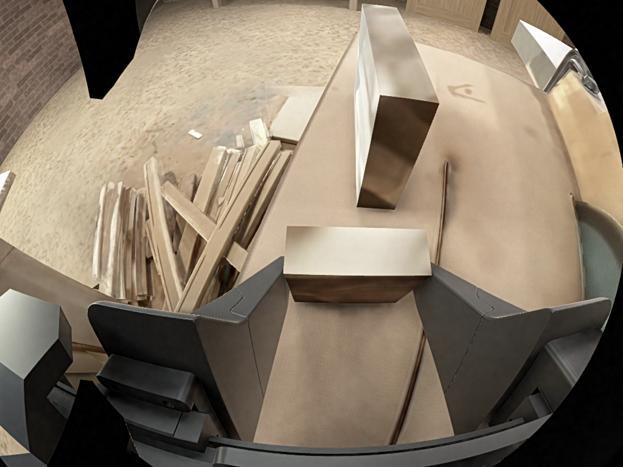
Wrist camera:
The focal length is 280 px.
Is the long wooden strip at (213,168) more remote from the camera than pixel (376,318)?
Yep.
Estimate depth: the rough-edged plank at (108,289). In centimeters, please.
About 82.8 cm.
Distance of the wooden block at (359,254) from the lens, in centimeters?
About 9.6 cm.
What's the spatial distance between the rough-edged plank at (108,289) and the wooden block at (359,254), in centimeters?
About 107.8 cm.
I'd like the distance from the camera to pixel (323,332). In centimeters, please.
About 13.2 cm.
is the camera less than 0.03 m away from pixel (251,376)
Nope.
